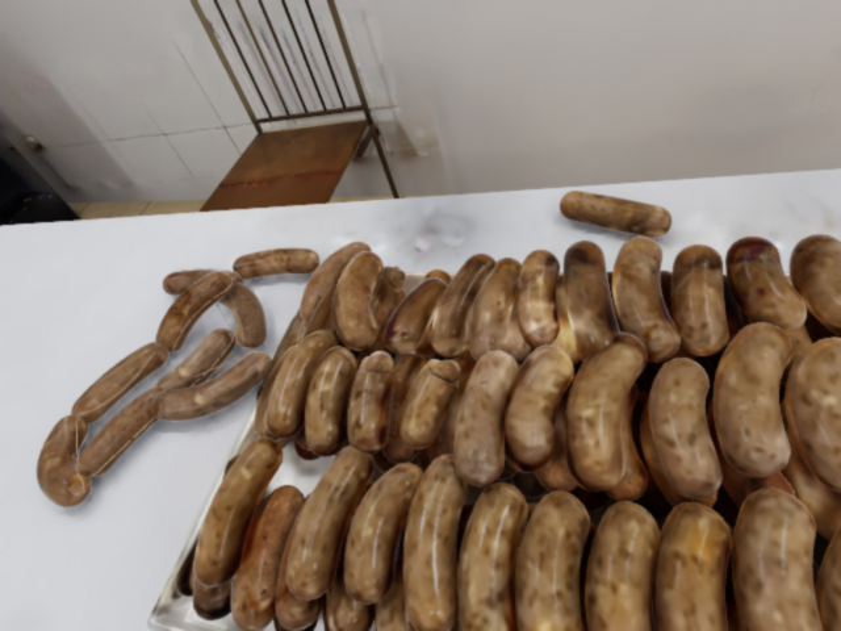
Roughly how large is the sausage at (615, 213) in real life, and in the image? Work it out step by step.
Real size ~ 11.4 cm
Edge pixels: (559, 202), (671, 225)
Size in the image = sqrt((671 - 559)**2 + (225 - 202)**2) = 114 px
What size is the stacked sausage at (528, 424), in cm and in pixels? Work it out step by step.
Real size ~ 8.7 cm
Edge pixels: (517, 470), (550, 345)
Size in the image = sqrt((550 - 517)**2 + (470 - 345)**2) = 129 px
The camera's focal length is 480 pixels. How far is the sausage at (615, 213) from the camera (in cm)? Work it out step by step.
Distance = focal length * real size / size in the image = 480 * 11.4 / 114 = 48.0 cm
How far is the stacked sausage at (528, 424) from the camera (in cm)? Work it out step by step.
Distance = focal length * real size / size in the image = 480 * 8.7 / 129 = 32.4 cm
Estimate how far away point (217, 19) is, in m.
1.569
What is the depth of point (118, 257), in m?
0.746
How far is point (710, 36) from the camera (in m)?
1.221
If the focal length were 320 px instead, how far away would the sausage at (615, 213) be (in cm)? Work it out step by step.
Distance = focal length * real size / size in the image = 320 * 11.4 / 114 = 32.0 cm
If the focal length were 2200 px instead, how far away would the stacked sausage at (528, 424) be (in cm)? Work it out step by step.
Distance = focal length * real size / size in the image = 2200 * 8.7 / 129 = 148.4 cm
